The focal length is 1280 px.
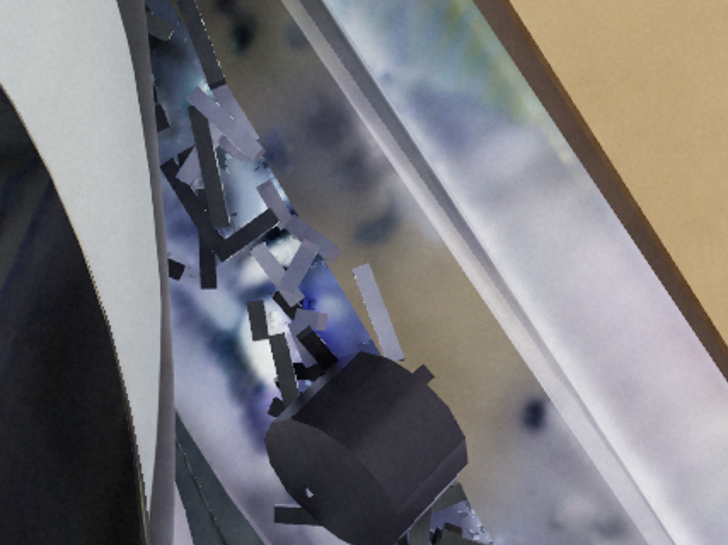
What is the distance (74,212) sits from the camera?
0.445ft

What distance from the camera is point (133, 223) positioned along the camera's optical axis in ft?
0.49

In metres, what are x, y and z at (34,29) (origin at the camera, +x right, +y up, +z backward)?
(-0.036, 0.027, -0.137)

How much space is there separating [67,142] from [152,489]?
4.3cm

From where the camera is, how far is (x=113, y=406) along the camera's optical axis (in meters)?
0.20

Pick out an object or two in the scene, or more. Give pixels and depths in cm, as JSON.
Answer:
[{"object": "dark pliers", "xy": [229, 532], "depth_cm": 22.9}]

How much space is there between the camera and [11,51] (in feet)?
0.43

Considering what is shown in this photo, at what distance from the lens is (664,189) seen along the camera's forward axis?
23.3cm

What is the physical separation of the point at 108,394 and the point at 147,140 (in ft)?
0.20

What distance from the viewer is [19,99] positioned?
0.13m

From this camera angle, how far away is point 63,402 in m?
0.22

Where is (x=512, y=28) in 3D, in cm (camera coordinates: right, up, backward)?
(2.5, 4.3, -23.9)

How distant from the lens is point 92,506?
0.21m

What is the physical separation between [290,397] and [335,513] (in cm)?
2.1
